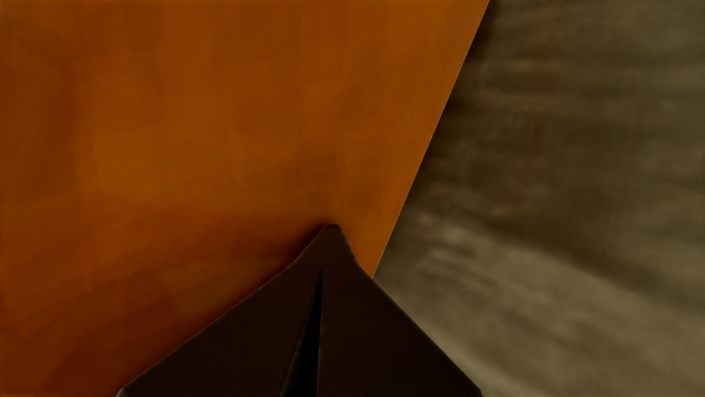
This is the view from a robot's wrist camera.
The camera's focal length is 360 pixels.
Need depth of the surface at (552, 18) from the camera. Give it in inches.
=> 6.7 in from the camera.
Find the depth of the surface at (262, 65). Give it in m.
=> It's roughly 0.086 m from the lens.
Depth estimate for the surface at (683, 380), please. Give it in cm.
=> The depth is 11.5 cm.
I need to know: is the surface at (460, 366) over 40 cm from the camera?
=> No.
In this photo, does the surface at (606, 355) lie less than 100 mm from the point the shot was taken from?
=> No.
